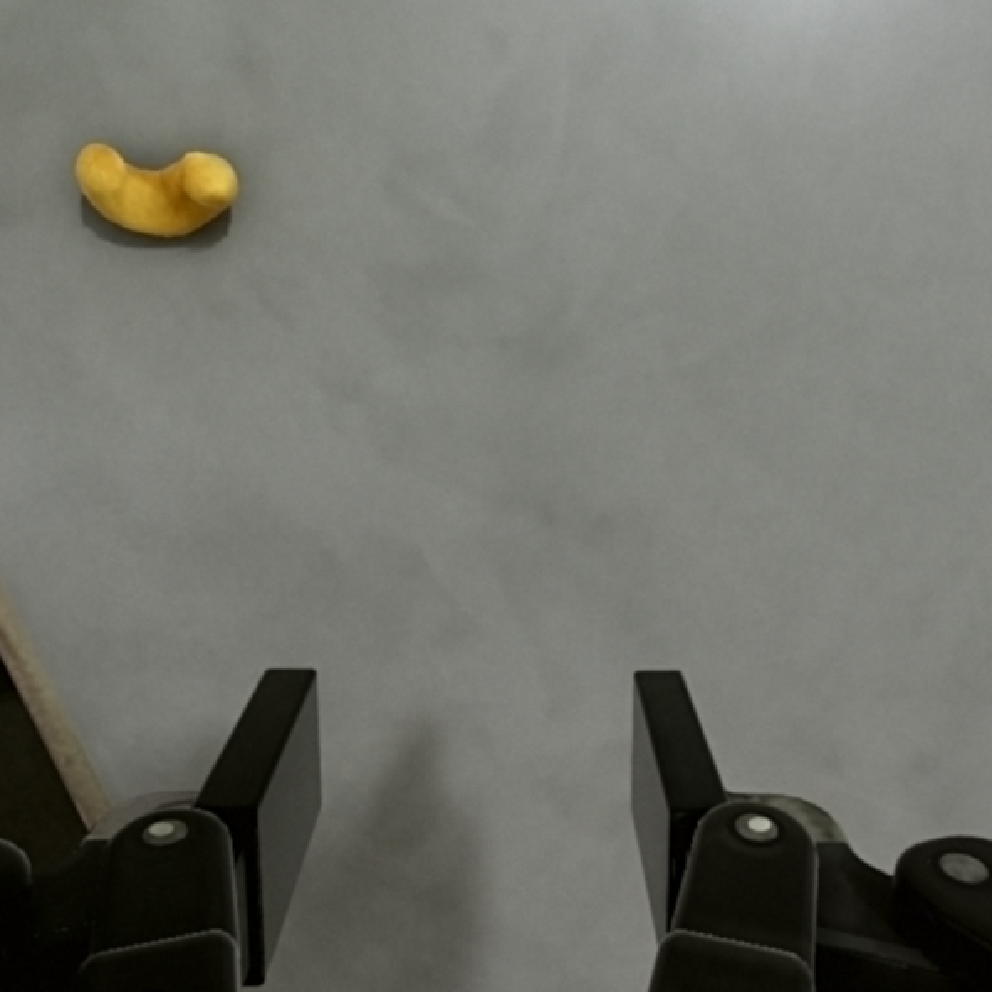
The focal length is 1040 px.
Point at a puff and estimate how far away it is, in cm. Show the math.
Location: (210, 178)
Endpoints: (80, 186), (234, 198)
Size in the image = √((234 - 80)² + (198 - 186)²) = 154 px
True size ≈ 3.6 cm
Distance = focal length × true size / size in the image = 1040 × 3.6 / 154 = 24.3 cm
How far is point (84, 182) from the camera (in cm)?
24.4
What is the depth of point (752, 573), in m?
0.280
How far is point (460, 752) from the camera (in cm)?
28.7
